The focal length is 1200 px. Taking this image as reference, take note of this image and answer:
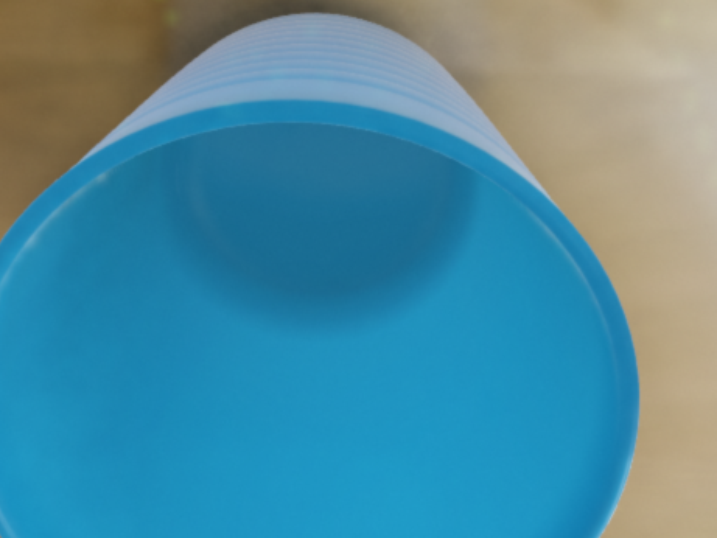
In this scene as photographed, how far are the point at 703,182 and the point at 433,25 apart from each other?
0.186ft

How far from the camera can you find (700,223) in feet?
0.713

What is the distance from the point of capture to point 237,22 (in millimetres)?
201

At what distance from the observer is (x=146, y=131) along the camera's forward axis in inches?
4.70

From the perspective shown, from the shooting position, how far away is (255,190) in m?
0.210

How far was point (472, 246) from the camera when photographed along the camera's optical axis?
20.2cm

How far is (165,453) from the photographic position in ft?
0.570

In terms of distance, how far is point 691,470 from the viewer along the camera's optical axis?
0.240 meters

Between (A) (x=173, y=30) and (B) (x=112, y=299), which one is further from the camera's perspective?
(A) (x=173, y=30)

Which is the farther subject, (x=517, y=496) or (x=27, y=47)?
(x=27, y=47)

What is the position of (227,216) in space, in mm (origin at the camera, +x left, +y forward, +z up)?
(23, 212, 9)

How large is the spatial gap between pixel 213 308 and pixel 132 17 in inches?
2.01

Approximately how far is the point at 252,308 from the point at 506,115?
0.056 m

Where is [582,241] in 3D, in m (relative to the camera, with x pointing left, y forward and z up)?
(-0.023, 0.124, 0.003)

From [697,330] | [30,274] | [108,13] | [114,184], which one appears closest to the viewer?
[30,274]

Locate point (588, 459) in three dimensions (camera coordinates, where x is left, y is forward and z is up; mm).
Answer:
(-28, 144, -23)

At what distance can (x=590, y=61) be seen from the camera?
0.205 meters

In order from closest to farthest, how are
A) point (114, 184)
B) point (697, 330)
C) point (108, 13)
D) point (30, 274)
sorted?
point (30, 274) → point (114, 184) → point (108, 13) → point (697, 330)

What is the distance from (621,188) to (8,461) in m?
0.120

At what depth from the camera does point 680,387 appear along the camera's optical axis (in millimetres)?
232

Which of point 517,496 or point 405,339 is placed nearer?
point 517,496

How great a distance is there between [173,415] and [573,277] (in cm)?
7.0

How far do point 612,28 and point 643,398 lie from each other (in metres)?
0.074
